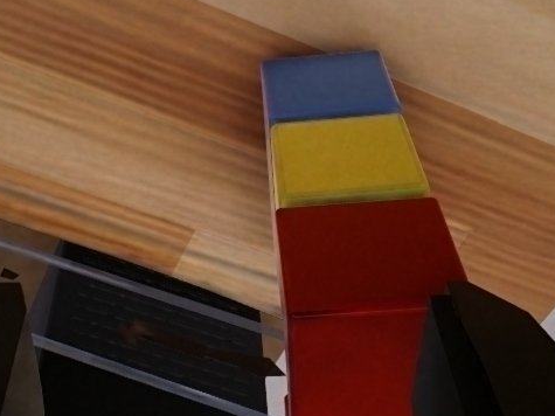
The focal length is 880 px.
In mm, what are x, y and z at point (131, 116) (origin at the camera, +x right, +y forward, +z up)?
(-36, 217, 23)

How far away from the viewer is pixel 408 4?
205mm

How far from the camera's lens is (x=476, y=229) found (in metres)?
0.24

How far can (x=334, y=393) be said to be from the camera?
15.0 cm

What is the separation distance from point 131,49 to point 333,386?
98 millimetres

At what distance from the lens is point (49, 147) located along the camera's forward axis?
0.723 ft

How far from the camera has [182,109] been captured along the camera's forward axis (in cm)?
21.7

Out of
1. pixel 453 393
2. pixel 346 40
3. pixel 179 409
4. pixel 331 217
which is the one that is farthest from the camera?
pixel 179 409

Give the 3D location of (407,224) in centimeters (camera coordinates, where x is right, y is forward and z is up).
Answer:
(2.2, 15.6, -0.3)

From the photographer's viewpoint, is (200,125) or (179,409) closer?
(200,125)

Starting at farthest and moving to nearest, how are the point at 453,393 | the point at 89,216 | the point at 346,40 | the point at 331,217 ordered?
the point at 89,216, the point at 346,40, the point at 331,217, the point at 453,393

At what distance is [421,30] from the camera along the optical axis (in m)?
0.21

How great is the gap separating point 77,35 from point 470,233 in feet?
0.39

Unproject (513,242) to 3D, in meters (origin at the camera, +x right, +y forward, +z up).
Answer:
(0.065, 0.249, -0.009)

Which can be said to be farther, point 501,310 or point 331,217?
point 331,217

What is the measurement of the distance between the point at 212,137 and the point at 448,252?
0.09m

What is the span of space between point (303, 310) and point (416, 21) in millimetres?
95

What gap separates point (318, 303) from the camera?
141 mm

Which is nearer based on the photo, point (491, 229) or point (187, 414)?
point (491, 229)

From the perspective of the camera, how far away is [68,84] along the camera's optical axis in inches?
8.29

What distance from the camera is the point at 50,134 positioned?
218mm

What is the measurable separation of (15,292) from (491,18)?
5.52 inches

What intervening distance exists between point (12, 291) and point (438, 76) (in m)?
0.14
